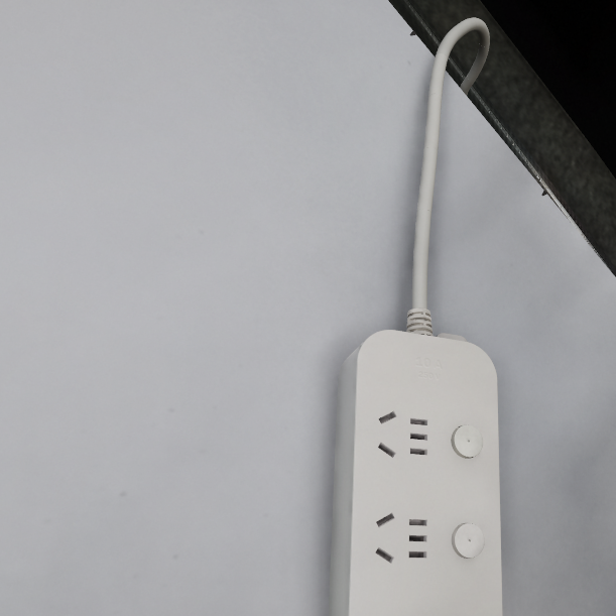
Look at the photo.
Depth of the white power cord at (428, 143) from the viewer, in cm? Round it. Digits only. 32
Checking: how far is point (22, 243) from point (90, 373), in cm? Round it. Digits only. 6
Identify the one closer to the camera: the white power strip at (418, 607) or point (22, 243). white power strip at (418, 607)
Which is farther out, point (328, 88) or point (328, 374)? point (328, 88)
